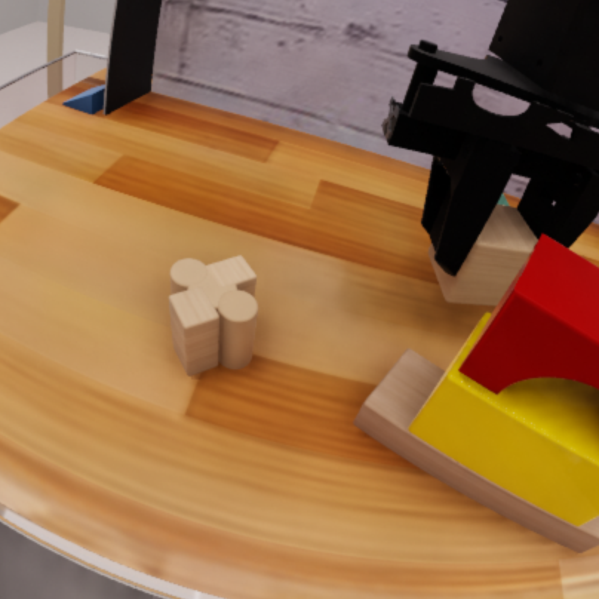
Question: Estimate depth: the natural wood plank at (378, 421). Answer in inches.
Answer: 4.9

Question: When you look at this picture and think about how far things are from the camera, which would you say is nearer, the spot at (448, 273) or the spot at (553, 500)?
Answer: spot at (553, 500)

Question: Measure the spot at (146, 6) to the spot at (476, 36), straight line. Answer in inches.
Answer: 8.0

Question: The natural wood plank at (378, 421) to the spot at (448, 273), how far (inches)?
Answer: 2.2

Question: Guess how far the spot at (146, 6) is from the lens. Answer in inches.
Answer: 8.4

